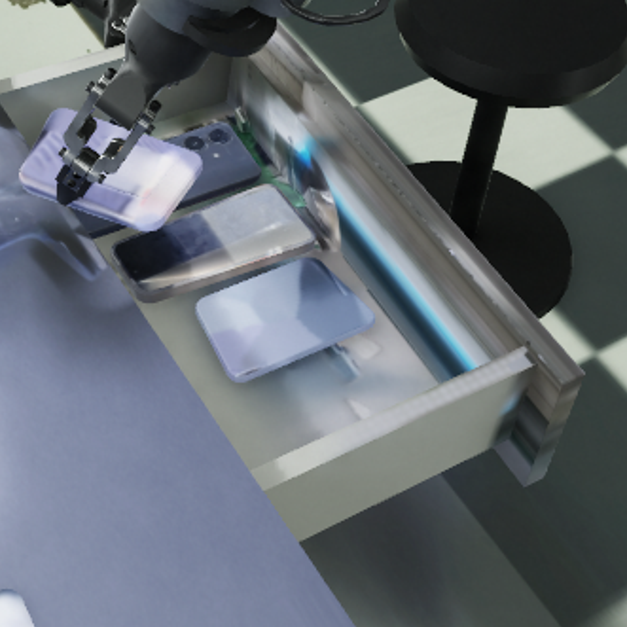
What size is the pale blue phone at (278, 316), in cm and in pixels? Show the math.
True size ≈ 12.5 cm
Edge pixels: (212, 344), (348, 287)
Apparent size = sqrt((348 - 212)^2 + (344 - 287)^2) = 147 px
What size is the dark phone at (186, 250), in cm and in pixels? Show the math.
True size ≈ 16.4 cm
Edge pixels: (119, 273), (299, 213)
Apparent size = sqrt((299 - 119)^2 + (273 - 213)^2) = 190 px
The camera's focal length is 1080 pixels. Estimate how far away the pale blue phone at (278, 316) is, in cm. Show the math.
Depth = focal length * true size / apparent size = 1080 * 12.5 / 147 = 91.8 cm
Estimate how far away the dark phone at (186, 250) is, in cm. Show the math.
Depth = focal length * true size / apparent size = 1080 * 16.4 / 190 = 93.2 cm
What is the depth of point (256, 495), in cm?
63.3
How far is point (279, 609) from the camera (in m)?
0.59
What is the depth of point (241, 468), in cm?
64.3
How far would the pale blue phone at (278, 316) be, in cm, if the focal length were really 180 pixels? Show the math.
Depth = focal length * true size / apparent size = 180 * 12.5 / 147 = 15.3 cm
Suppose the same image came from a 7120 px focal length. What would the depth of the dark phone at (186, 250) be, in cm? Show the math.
Depth = focal length * true size / apparent size = 7120 * 16.4 / 190 = 614.6 cm
